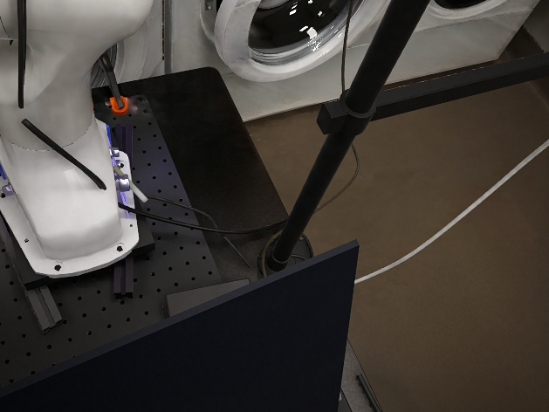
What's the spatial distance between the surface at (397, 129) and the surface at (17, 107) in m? 1.62
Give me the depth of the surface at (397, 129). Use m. 2.01
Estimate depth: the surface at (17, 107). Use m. 0.56
